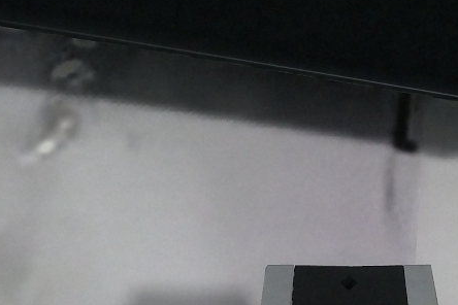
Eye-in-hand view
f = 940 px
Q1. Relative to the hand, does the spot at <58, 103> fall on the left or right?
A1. Left.

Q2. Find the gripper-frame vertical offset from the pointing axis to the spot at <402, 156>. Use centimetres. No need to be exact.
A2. 2 centimeters down.

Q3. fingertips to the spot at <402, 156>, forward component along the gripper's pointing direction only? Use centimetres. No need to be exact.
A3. 10 centimeters.

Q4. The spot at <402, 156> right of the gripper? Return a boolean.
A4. True

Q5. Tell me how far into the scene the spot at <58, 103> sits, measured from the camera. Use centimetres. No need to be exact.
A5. 26 centimeters.

